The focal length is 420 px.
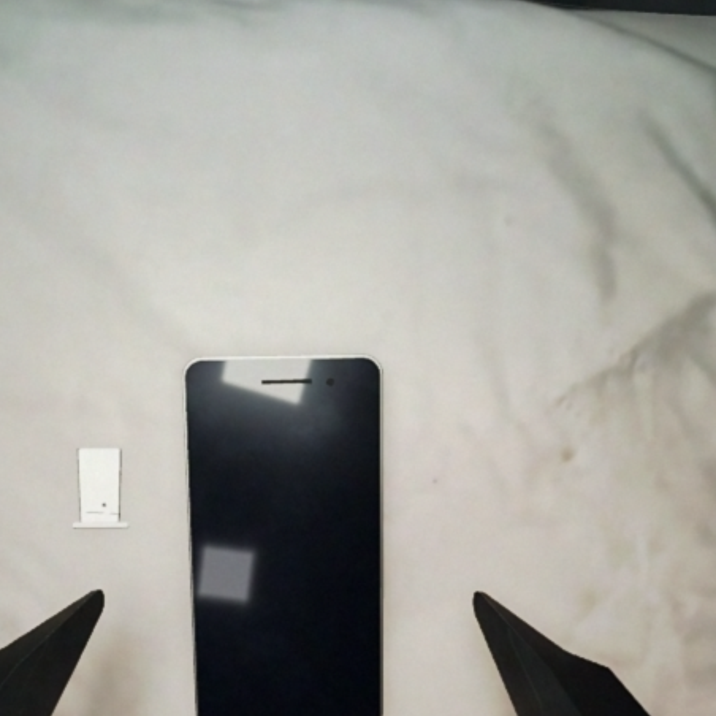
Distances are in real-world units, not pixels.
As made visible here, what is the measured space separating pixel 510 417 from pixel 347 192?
0.109 meters

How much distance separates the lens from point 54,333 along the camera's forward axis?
0.155 metres

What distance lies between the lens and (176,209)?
0.553 ft

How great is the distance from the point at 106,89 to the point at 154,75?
0.019 metres

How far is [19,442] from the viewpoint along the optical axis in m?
0.146

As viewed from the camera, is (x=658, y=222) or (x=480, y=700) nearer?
(x=480, y=700)

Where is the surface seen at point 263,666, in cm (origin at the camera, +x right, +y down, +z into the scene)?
(-3.8, 12.5, 13.9)

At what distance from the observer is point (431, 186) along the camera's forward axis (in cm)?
18.4

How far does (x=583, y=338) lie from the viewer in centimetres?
18.4

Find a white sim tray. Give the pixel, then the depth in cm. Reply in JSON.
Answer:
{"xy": [99, 493], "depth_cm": 14.7}

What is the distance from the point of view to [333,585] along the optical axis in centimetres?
14.8

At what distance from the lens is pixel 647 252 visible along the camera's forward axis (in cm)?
19.3

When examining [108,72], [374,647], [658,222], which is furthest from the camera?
[658,222]

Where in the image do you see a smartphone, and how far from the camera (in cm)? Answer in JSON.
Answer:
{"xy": [260, 561], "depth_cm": 14.5}

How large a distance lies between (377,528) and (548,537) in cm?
7.4

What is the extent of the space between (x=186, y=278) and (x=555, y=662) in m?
0.166

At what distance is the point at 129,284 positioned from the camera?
16.2 cm

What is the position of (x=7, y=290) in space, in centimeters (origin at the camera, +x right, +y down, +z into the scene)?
(-13.9, -2.4, 15.5)

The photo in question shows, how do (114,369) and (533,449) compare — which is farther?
(533,449)
